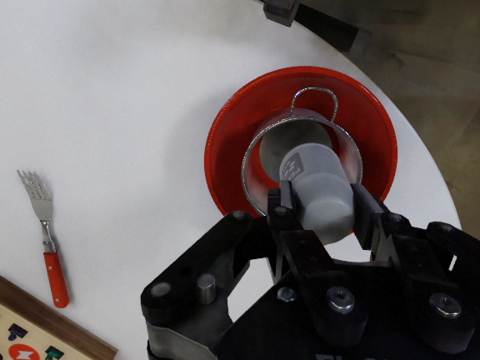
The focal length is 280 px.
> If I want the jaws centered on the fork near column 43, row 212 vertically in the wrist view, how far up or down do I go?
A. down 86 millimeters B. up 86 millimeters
A.
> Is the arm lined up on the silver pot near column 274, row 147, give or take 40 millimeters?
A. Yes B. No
A.
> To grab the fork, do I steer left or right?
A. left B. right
A.
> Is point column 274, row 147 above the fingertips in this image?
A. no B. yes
B.
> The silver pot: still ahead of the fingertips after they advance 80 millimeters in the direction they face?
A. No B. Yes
B.
